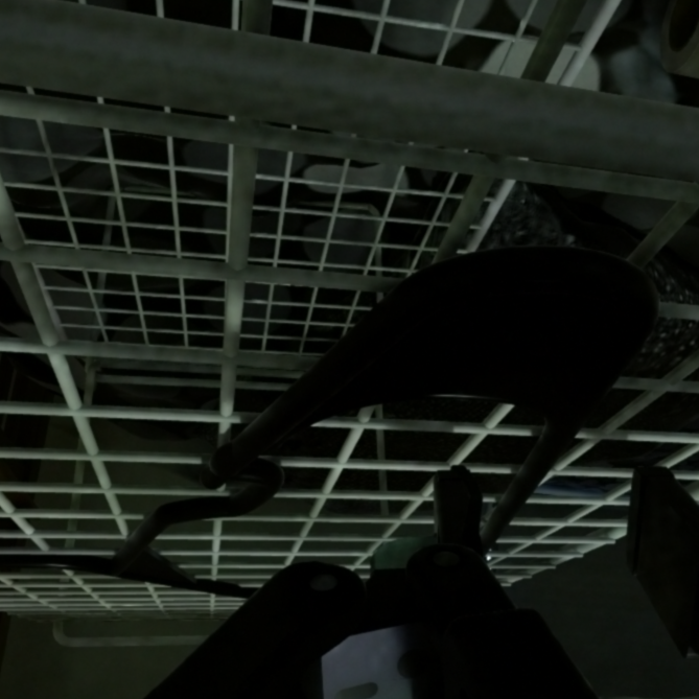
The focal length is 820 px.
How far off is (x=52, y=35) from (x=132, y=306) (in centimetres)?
78.0

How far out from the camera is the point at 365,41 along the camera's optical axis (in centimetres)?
53.9

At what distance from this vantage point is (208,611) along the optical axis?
1.552 ft

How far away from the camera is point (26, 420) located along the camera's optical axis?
1.323 meters

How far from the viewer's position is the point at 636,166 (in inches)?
2.50

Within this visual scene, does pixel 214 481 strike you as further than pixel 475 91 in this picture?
Yes

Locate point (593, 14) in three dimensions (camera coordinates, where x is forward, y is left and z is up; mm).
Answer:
(514, -153, 207)

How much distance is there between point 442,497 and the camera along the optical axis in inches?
5.81

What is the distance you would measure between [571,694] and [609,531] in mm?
209

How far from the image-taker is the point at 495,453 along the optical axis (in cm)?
85.2

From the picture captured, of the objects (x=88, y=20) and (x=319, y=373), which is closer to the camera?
(x=88, y=20)

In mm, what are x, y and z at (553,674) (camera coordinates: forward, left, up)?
(84, -22, -35)

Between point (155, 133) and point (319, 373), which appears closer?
point (155, 133)

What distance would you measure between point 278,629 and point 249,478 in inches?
2.89

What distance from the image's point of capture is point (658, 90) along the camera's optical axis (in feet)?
1.827

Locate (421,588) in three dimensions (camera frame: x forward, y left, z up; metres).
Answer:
(0.112, -0.010, -0.034)

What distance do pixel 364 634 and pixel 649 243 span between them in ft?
0.216

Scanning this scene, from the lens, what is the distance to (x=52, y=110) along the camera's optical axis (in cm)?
8.3

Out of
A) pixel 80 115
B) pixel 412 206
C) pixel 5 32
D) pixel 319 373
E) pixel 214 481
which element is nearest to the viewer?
pixel 5 32

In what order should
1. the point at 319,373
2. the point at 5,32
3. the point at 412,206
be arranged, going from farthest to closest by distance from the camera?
the point at 412,206 → the point at 319,373 → the point at 5,32

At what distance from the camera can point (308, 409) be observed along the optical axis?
0.135 meters

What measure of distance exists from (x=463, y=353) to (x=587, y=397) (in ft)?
0.089

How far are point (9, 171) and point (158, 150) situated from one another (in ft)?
0.327
